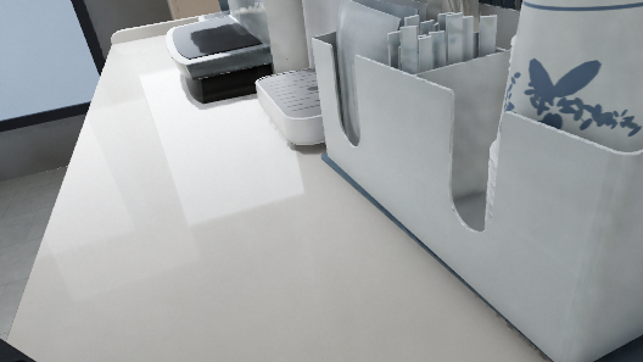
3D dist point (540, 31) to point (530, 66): 14 mm
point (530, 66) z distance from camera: 187 mm
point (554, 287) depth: 192 mm
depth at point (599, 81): 172 mm
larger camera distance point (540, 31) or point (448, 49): point (448, 49)
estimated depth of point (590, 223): 167 mm
